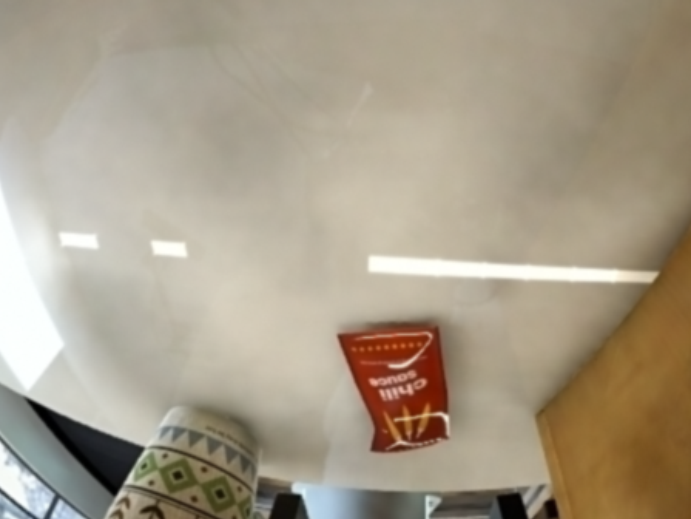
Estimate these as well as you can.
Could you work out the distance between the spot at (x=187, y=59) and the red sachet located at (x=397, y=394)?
around 5.6 inches
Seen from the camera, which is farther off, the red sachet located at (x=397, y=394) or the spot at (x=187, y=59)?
the red sachet located at (x=397, y=394)
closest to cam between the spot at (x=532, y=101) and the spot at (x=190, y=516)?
the spot at (x=532, y=101)
